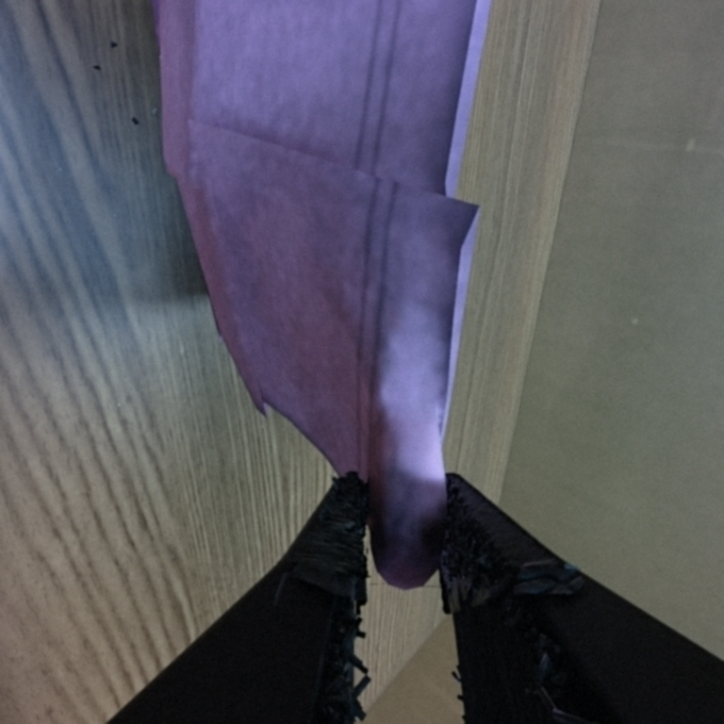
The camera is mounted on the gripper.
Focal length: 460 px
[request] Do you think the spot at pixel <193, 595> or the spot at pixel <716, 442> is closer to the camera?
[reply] The spot at pixel <193, 595>
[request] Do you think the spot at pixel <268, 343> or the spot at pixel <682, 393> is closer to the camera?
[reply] The spot at pixel <268, 343>
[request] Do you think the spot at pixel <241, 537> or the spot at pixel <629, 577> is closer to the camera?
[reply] The spot at pixel <241, 537>
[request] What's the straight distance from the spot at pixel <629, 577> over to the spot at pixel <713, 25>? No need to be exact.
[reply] About 0.67m
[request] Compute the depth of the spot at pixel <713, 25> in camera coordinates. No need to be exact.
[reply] About 0.43m
